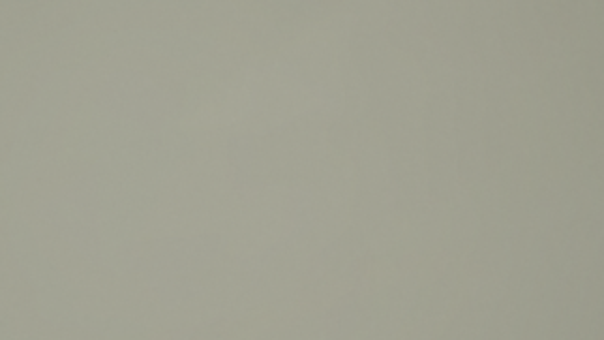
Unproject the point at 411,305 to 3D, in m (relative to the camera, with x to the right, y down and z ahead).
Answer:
(0.016, 0.020, 0.658)

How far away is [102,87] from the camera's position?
2.087 ft

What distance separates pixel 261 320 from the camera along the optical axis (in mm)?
659

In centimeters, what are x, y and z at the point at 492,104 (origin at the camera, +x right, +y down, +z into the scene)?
(2.7, -0.9, 63.8)

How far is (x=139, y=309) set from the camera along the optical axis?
65.8 cm

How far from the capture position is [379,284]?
0.66m

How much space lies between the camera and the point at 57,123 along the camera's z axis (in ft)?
2.10

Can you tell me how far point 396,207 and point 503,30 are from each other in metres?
0.03

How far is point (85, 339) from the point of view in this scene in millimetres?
660

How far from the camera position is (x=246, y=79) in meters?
0.64

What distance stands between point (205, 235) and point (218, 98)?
0.079 ft

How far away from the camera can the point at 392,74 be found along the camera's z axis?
635mm

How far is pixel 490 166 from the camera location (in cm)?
64.4

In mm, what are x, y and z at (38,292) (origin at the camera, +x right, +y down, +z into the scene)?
(-39, 18, 656)
